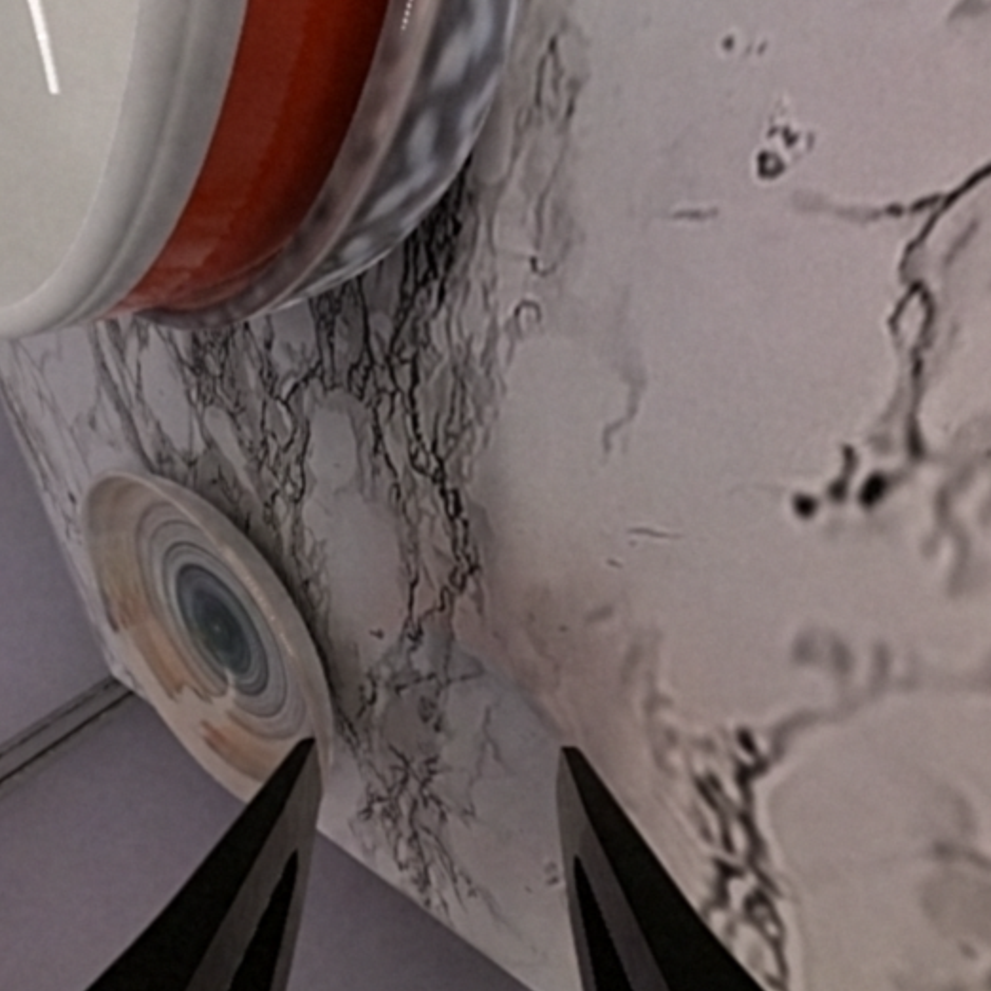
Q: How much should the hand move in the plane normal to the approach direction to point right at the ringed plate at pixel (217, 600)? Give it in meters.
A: 0.115 meters left, then 0.063 meters down
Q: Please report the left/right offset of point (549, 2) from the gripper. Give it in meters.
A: 0.021 meters right
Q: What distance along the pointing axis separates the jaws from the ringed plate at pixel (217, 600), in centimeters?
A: 12.7 centimeters
